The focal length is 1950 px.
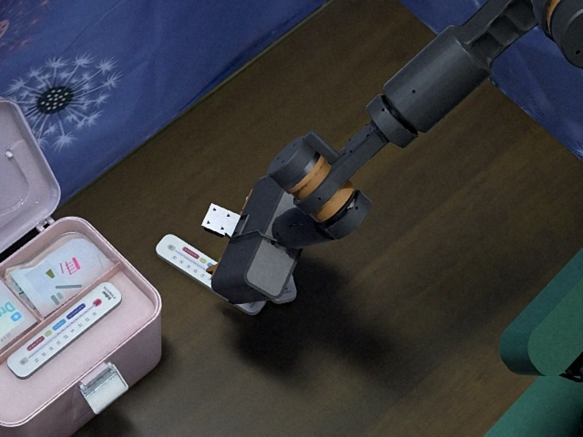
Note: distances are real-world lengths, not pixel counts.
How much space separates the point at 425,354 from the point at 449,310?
62 mm

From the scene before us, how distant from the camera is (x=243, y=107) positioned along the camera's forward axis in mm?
2348

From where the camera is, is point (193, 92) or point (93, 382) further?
point (193, 92)

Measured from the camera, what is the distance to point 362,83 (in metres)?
2.368

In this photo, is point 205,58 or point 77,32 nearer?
point 77,32

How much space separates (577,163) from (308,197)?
1.857 feet

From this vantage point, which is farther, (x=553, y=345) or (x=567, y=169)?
(x=567, y=169)

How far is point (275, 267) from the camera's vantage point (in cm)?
199.6

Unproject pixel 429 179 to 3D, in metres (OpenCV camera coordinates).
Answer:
(0.163, -0.046, 2.304)

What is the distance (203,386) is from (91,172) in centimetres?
30.6

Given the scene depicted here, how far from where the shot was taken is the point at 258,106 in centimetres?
235.0

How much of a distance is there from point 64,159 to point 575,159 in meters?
0.606

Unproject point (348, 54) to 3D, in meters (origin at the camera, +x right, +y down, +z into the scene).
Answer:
(0.070, -0.202, 2.388)

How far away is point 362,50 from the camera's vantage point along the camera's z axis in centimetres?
239.1

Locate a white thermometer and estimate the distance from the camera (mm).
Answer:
(20, 360), 2054 mm

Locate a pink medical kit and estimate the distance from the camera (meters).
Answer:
(86, 398), 2.038 meters

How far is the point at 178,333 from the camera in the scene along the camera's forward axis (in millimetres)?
2202

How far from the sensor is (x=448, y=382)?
2.178m

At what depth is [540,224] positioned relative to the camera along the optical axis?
227.8cm
